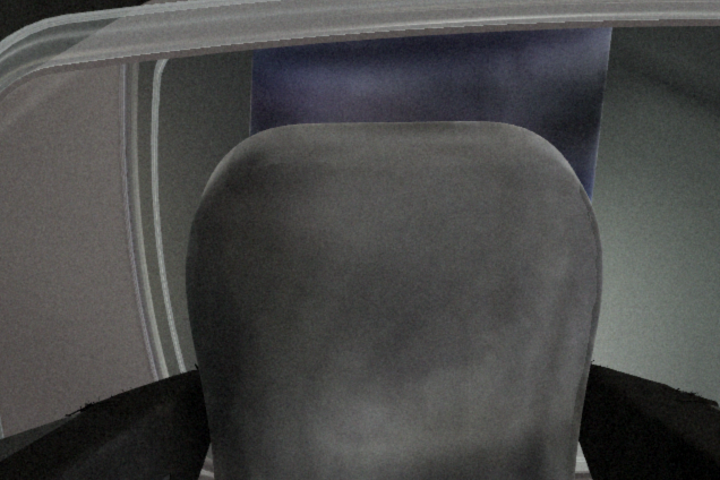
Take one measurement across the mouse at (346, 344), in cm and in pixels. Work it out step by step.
True size ≈ 5.7 cm
Edges: (193, 344), (594, 344)
Size in the image = 594 - 193 = 401 px
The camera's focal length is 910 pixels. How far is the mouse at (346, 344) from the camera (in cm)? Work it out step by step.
Depth = focal length · true size / size in the image = 910 · 5.7 / 401 = 12.9 cm
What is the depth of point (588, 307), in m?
0.13
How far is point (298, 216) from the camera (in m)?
0.12
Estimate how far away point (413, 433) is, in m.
0.12
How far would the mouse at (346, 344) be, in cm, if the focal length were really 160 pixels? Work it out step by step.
Depth = focal length · true size / size in the image = 160 · 5.7 / 401 = 2.3 cm
